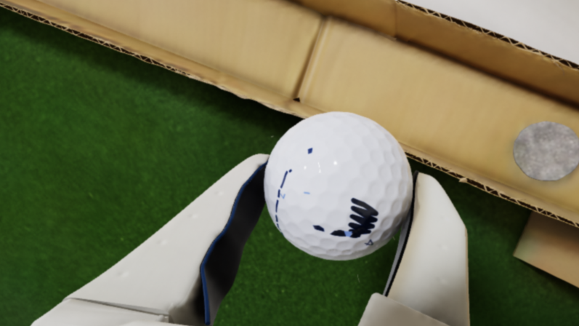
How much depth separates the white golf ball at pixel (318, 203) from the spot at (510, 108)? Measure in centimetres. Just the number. 8.5
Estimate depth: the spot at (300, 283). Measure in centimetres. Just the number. 21.3
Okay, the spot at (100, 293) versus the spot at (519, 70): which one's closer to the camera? spot at (100, 293)
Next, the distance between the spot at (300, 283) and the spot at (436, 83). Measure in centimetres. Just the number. 13.6
